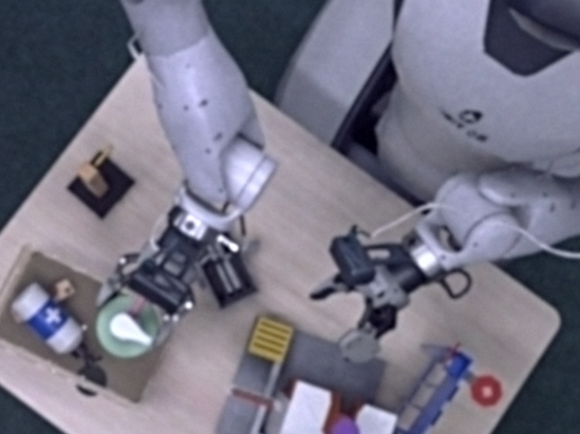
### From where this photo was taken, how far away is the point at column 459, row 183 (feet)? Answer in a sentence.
That's 4.2 ft.

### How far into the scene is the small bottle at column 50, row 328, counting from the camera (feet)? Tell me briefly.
4.8 ft or so.

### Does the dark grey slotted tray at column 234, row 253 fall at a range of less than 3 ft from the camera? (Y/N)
N

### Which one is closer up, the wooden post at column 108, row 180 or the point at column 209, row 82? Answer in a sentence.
Pretty sure it's the point at column 209, row 82.

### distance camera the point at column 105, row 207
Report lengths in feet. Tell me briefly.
5.1 ft, roughly.

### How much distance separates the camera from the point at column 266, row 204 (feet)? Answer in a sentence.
I'd say 5.2 ft.

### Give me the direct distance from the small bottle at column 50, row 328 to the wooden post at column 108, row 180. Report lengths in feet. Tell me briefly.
About 0.8 ft.

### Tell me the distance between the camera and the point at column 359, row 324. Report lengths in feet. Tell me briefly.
Around 4.2 ft.

